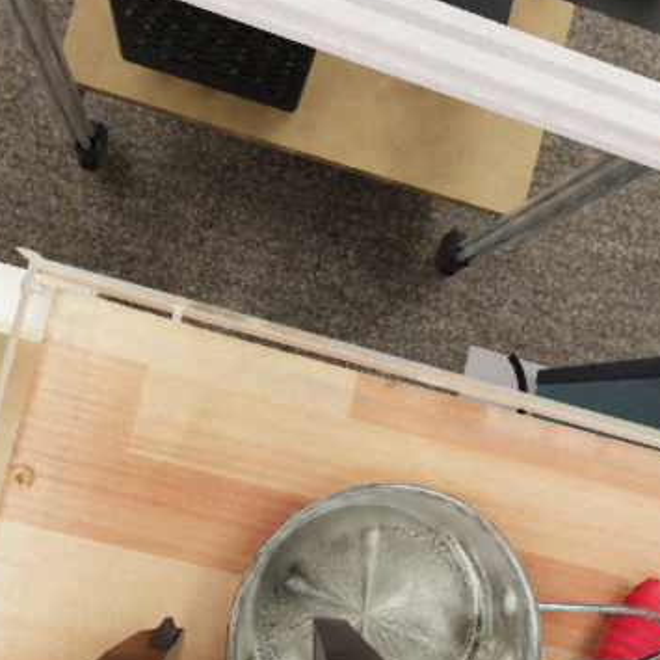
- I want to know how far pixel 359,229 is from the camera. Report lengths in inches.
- Along the camera's viewing axis, pixel 359,229 is 30.8 inches out.
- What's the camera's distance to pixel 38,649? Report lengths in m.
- Pixel 38,649 appears at a camera distance of 0.187 meters.
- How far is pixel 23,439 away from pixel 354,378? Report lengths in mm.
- The real-world distance between pixel 23,439 and pixel 354,378 is approximately 110 millimeters.
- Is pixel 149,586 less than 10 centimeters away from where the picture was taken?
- no
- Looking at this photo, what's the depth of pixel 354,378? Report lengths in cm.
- The depth of pixel 354,378 is 21.9 centimeters.
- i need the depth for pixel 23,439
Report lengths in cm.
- Relative to the camera, pixel 23,439 sits at a depth of 19.5 centimeters.
